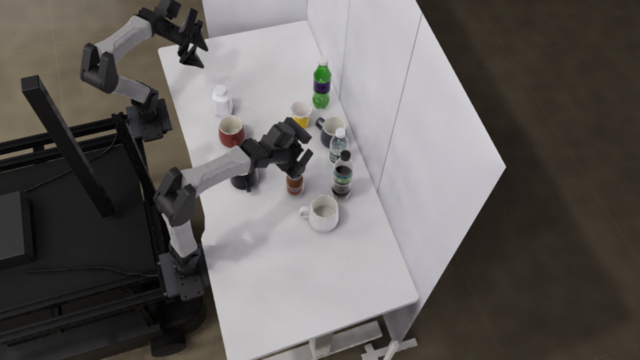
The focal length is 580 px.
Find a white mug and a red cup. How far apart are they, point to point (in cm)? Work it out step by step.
White mug: pixel (327, 220), depth ≈ 180.0 cm
Red cup: pixel (228, 131), depth ≈ 203.7 cm
Difference across the image ≈ 45.2 cm
Depth difference = 203.7 - 180.0 = 23.7 cm
Straight-line distance = √(difference across the image² + depth difference²) = √(45.2² + 23.7²) = 51.0 cm
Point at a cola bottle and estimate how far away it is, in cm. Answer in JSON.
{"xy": [346, 171], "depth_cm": 176.3}
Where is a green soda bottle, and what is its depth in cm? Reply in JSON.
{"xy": [323, 80], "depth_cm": 195.7}
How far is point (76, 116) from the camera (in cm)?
296.4
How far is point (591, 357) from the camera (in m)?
2.441
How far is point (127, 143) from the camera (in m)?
1.648
